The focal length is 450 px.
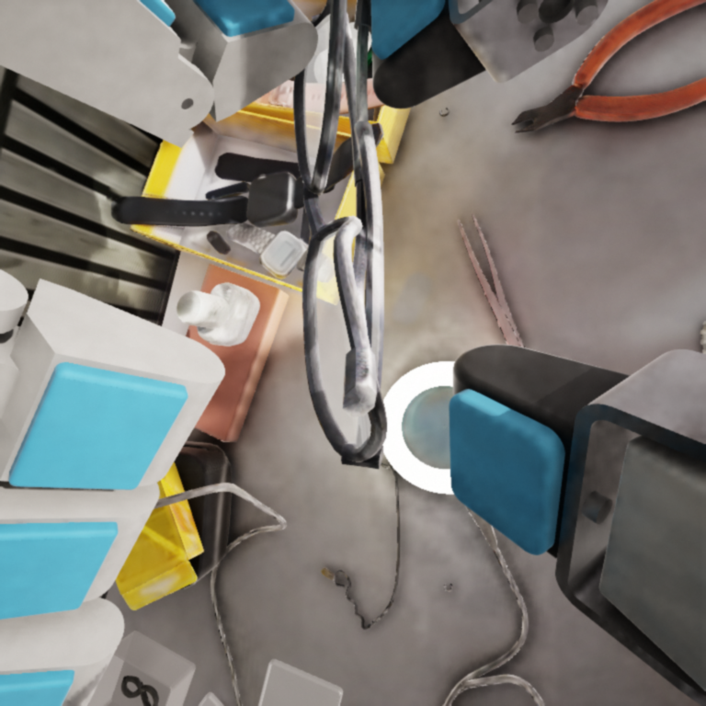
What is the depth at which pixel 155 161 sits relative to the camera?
12.38 inches

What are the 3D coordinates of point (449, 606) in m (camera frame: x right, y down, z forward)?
(0.061, 0.160, 0.282)

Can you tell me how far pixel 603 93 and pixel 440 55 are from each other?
248 mm

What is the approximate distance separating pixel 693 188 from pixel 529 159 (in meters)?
0.095

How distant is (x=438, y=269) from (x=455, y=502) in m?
0.154

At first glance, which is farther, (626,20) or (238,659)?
(238,659)

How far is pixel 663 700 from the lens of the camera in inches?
9.67

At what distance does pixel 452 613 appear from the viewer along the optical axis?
28.1cm

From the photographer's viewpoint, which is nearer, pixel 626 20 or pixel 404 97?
pixel 404 97

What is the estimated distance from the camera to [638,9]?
0.281 m

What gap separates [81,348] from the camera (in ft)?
0.206

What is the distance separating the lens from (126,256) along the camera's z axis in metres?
0.332

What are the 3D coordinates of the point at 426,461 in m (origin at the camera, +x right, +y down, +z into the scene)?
(0.044, 0.065, 0.267)

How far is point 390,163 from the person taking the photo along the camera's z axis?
317 millimetres

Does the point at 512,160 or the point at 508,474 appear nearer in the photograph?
the point at 508,474

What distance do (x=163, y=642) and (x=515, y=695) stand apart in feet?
0.827

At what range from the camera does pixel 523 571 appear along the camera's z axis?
10.68 inches
